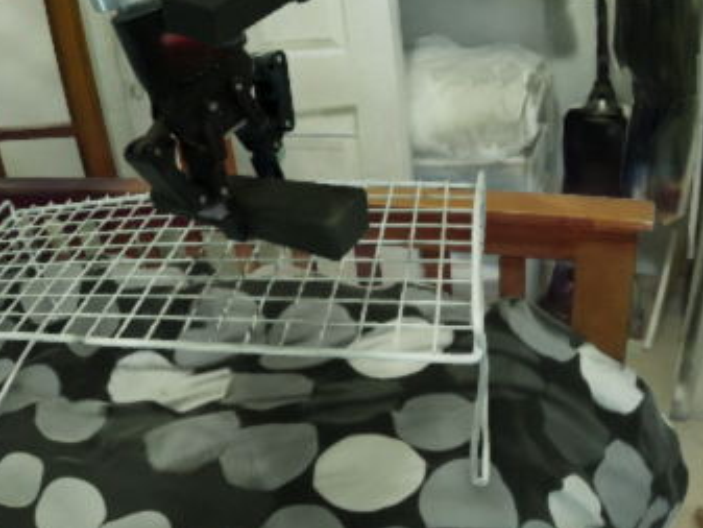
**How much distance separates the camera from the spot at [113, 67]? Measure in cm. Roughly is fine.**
189

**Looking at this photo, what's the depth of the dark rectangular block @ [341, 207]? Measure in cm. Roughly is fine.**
40

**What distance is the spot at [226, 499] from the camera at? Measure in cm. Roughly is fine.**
56

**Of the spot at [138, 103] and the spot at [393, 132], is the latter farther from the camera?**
no

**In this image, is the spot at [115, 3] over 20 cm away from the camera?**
yes

